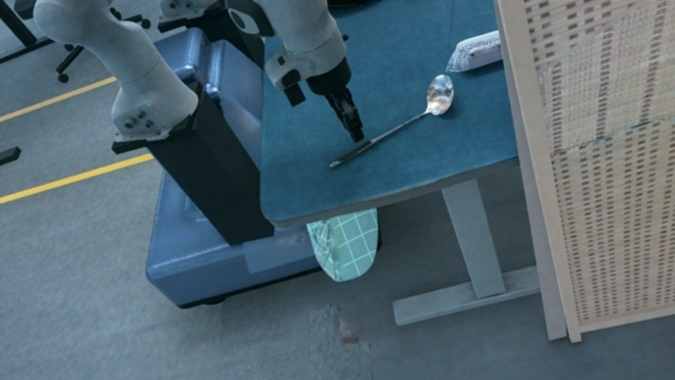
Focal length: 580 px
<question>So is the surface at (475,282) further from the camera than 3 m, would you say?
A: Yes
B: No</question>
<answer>B</answer>
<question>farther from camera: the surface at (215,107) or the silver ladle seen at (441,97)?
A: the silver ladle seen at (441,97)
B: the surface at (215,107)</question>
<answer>B</answer>
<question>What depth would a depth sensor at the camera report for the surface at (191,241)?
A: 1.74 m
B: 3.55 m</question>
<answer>A</answer>
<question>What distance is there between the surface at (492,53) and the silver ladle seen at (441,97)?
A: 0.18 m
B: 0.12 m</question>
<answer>B</answer>
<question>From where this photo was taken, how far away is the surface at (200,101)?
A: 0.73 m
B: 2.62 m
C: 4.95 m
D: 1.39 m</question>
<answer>D</answer>
